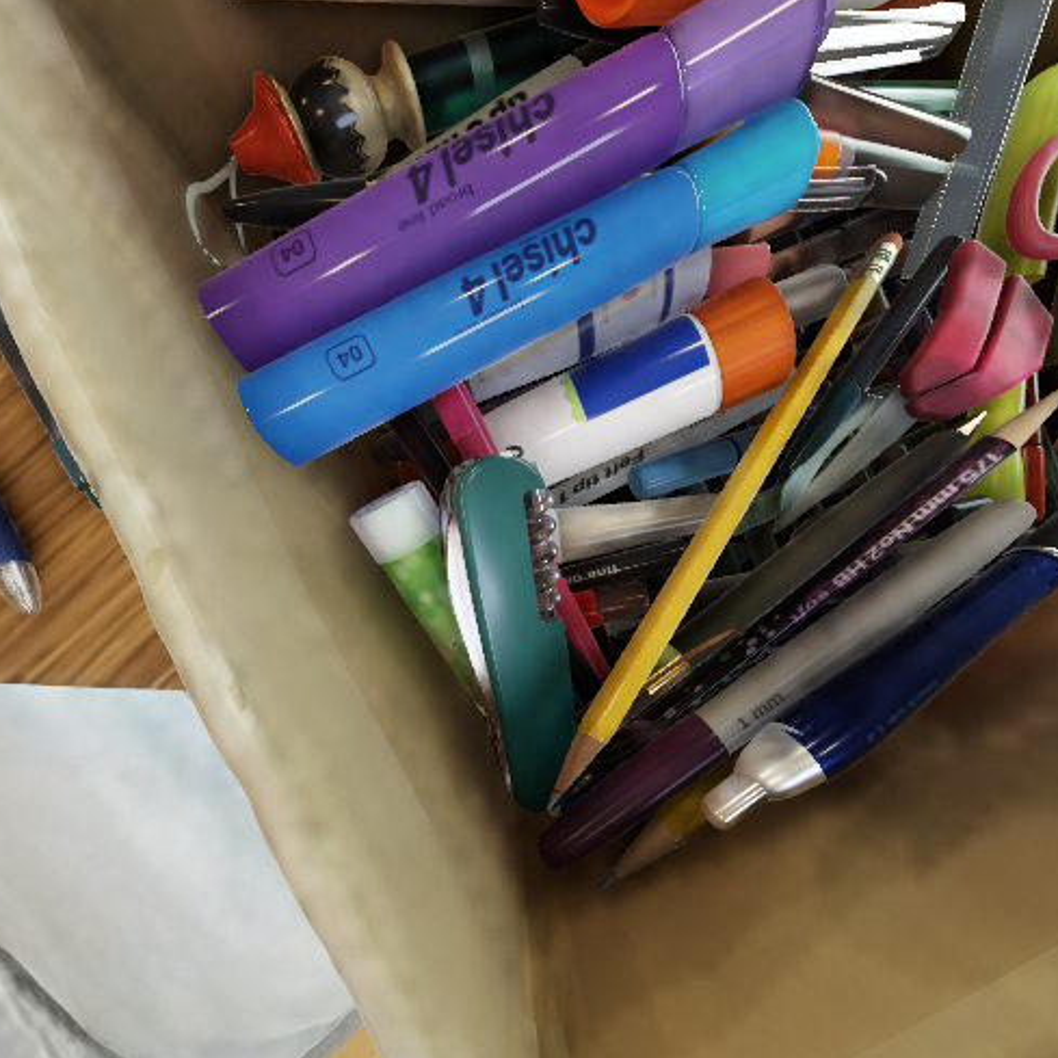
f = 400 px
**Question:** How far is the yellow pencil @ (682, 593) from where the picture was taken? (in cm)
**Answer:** about 8.3 centimeters

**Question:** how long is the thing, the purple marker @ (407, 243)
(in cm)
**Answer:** about 9.0 centimeters

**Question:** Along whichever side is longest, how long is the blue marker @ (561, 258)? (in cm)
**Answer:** about 9.1 centimeters

